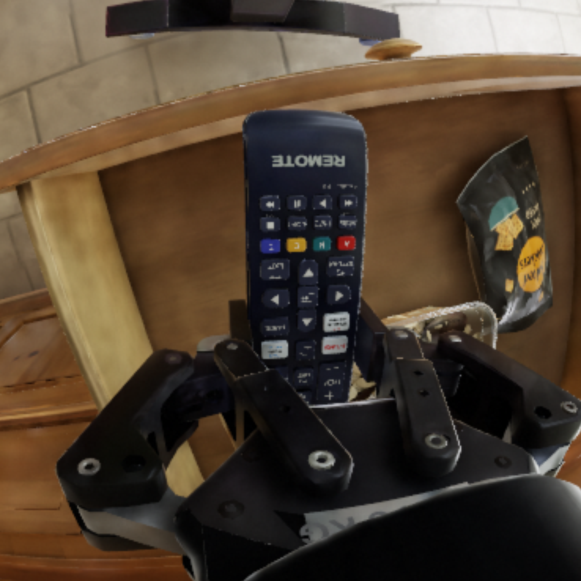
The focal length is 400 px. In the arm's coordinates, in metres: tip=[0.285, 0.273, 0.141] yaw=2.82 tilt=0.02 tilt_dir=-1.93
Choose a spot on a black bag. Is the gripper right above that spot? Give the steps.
Black bag: at (506, 241)
Going straight down, the gripper lands at: (258, 235)
Error right in the image ≈ 0.210 m
Error up in the image ≈ 0.003 m
Image right, in the arm's axes = (cos(yaw), sin(yaw)) = (cos(2.82), sin(2.82)) = (-0.949, 0.316)
Image up, in the arm's axes = (-sin(yaw), cos(yaw)) = (-0.316, -0.949)
Move = error right * image right + error up * image up = 0.210 * (-0.949, 0.316) + 0.003 * (-0.316, -0.949) = (-0.200, 0.064) m
Target = tip + move = (0.285, 0.273) + (-0.200, 0.064) = (0.085, 0.337) m
Distance to move = sqrt((-0.200)^2 + 0.064^2) = 0.210 m
Lined up (within 0.02 m)? 0.210 >= 0.02, so no
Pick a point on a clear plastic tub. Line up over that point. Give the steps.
Clear plastic tub: at (484, 321)
Going straight down, the gripper lands at: (258, 235)
Error right in the image ≈ 0.190 m
Error up in the image ≈ -0.065 m
Image right, in the arm's axes = (cos(yaw), sin(yaw)) = (cos(2.82), sin(2.82)) = (-0.949, 0.316)
Image up, in the arm's axes = (-sin(yaw), cos(yaw)) = (-0.316, -0.949)
Move = error right * image right + error up * image up = 0.190 * (-0.949, 0.316) + (-0.065) * (-0.316, -0.949) = (-0.160, 0.122) m
Target = tip + move = (0.285, 0.273) + (-0.160, 0.122) = (0.125, 0.395) m
Distance to move = sqrt((-0.160)^2 + 0.122^2) = 0.201 m
Lined up to begin with (within 0.02 m)? 0.201 >= 0.02, so no
